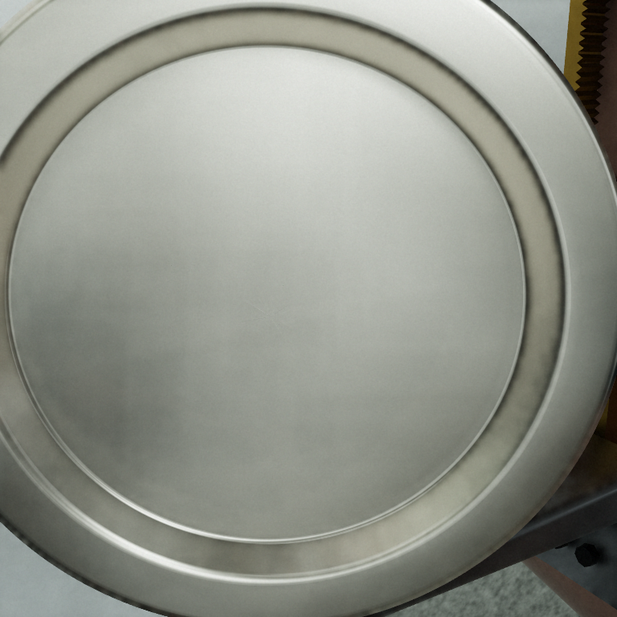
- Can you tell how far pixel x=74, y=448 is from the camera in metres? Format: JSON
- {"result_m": 0.078}
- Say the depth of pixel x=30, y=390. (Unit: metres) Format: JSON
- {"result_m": 0.075}
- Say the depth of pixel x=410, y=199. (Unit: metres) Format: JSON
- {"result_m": 0.071}
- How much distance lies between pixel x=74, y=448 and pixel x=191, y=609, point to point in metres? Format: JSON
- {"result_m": 0.021}
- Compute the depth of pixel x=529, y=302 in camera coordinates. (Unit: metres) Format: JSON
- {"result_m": 0.074}
